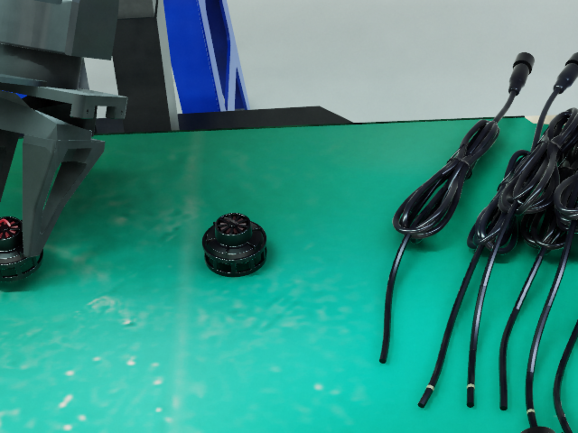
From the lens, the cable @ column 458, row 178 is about seventy-nine centimetres away.
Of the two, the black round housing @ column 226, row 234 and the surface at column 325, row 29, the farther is the surface at column 325, row 29.
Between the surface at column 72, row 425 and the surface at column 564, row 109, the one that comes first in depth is the surface at column 72, row 425.
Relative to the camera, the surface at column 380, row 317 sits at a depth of seventy-two centimetres.
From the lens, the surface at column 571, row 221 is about seventy-two centimetres away.
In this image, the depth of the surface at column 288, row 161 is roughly eighty-four centimetres.
